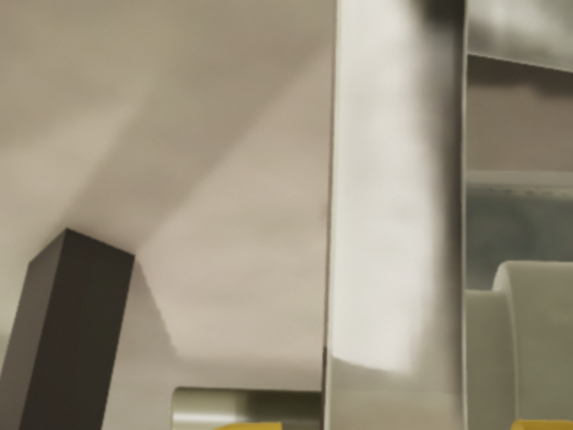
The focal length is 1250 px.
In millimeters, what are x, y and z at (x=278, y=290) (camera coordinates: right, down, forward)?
(-3, 24, 403)

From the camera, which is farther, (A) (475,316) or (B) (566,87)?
(B) (566,87)

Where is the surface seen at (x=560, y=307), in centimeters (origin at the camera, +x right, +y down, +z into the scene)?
(4.1, 1.4, 18.7)

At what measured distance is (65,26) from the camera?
307mm

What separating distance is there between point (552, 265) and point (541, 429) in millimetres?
112

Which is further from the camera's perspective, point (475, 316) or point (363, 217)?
point (475, 316)

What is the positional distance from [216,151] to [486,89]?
77 millimetres

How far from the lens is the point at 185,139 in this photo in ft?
1.12

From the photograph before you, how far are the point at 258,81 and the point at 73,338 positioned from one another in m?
0.10

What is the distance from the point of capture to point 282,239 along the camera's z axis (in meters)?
0.38

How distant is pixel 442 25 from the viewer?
114mm

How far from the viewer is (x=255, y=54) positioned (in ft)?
1.02

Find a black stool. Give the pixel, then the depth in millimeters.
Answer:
[78,336], 365 millimeters

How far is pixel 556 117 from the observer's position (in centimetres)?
32.5

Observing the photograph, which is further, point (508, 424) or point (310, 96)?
point (310, 96)

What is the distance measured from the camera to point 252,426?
91 millimetres

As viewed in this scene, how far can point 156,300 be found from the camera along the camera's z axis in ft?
1.35
